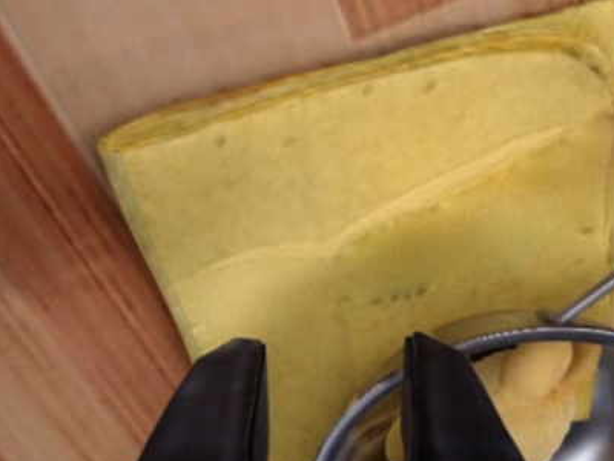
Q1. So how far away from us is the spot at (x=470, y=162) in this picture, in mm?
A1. 194 mm

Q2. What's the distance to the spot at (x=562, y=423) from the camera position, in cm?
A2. 20.8 cm

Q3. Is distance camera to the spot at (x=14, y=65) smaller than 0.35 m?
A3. yes

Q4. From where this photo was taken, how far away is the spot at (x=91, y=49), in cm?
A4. 17.7 cm

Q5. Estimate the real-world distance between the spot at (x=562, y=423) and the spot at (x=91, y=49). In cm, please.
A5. 13.2 cm

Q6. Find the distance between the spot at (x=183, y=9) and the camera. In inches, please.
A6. 6.8 in

